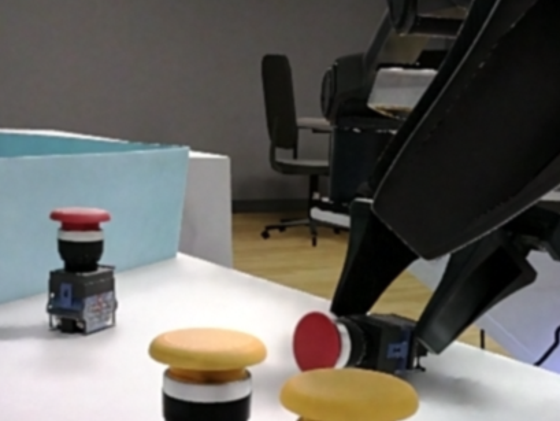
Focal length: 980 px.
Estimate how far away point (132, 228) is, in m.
0.832
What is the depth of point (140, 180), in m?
0.828
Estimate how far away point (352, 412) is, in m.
0.249
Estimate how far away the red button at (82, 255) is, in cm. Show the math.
Real size ≈ 8.1 cm
Endpoints: (82, 208), (82, 335)
Apparent size = 335 - 208 = 127 px
Distance from the camera = focal length * real size / apparent size = 980 * 8.1 / 127 = 62.5 cm
